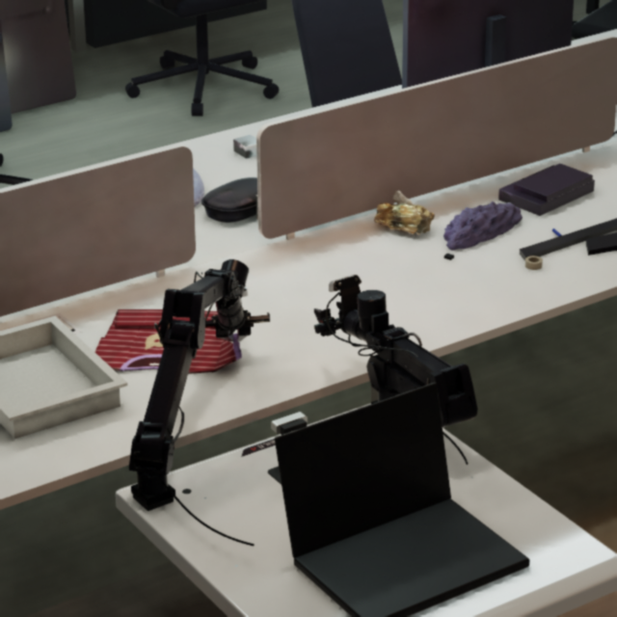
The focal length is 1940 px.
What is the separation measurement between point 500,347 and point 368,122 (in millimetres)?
1270

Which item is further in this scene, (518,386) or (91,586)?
(518,386)

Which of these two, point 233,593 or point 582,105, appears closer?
point 233,593

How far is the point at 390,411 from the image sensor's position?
3815 mm

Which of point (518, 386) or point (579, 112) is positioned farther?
point (518, 386)

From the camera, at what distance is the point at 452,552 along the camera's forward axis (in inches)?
148.12

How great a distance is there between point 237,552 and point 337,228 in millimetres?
1502

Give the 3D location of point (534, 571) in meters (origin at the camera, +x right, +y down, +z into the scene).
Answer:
(0.436, 0.507, 3.741)

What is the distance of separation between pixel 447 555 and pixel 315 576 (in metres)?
0.264

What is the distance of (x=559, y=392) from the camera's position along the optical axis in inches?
229.19

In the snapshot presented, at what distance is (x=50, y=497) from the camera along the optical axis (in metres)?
5.337

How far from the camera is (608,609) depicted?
4866 millimetres

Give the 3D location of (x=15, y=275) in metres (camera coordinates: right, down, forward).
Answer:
(-0.697, -0.079, 4.621)

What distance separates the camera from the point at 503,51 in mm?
5608

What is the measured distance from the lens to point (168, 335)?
403.2 centimetres

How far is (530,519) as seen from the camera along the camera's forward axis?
389.9 centimetres

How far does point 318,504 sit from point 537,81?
6.437 ft
